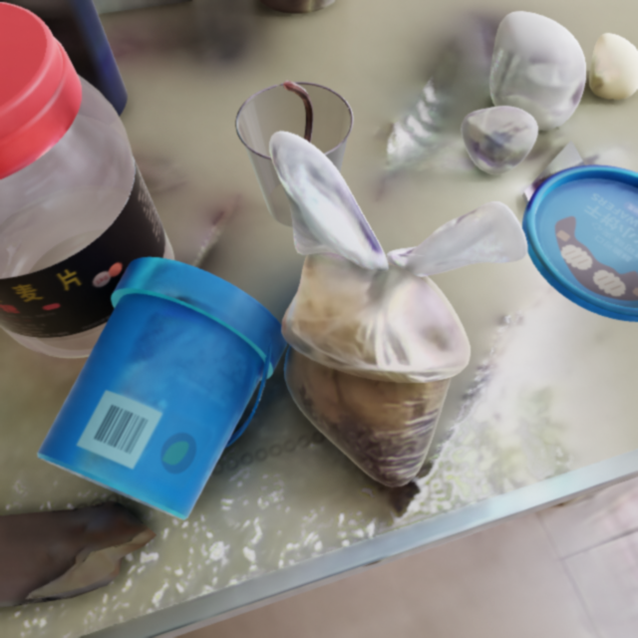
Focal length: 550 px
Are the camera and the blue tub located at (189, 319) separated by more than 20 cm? yes
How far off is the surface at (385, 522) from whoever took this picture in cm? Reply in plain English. Looking through the camera, the surface at (385, 522) is about 34.8 cm away.
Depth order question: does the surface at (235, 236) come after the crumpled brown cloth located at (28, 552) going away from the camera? yes
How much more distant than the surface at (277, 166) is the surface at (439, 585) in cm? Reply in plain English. The surface at (439, 585) is more remote from the camera than the surface at (277, 166) by 74.4 cm.
